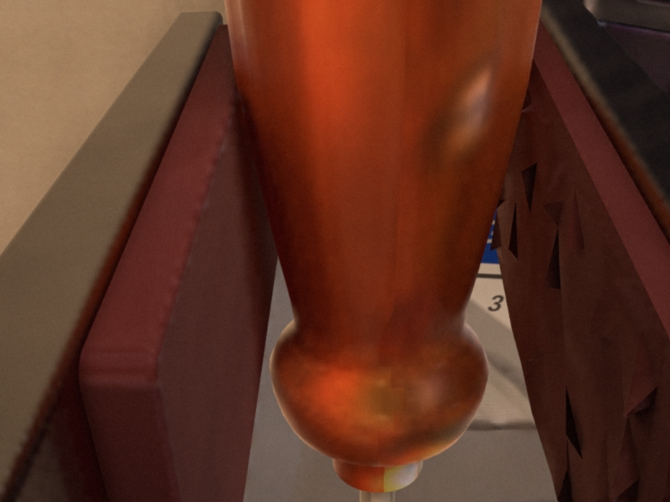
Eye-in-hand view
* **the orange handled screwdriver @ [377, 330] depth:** 5.9 cm.
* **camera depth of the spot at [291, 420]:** 6.5 cm.
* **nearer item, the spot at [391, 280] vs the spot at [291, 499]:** The spot at [391, 280].
